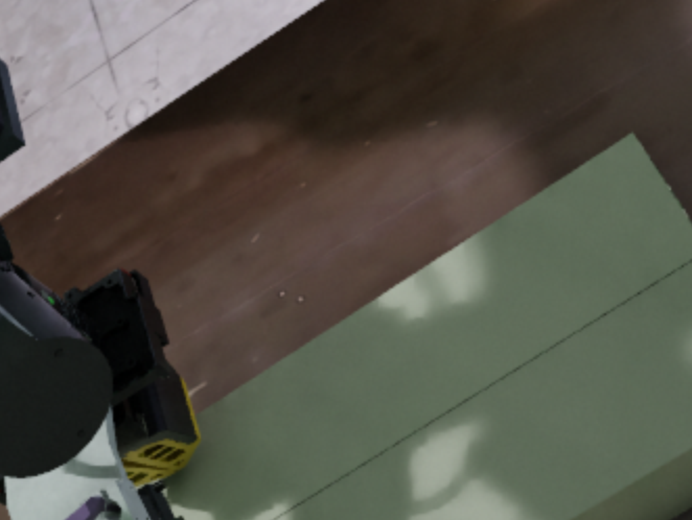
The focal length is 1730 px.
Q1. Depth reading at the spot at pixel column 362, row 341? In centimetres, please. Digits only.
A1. 77.7

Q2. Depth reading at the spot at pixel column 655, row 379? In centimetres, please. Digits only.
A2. 69.1

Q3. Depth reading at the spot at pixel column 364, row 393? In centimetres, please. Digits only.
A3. 76.1

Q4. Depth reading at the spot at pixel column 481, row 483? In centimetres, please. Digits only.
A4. 70.7

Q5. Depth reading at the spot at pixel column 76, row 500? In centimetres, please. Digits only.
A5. 68.2

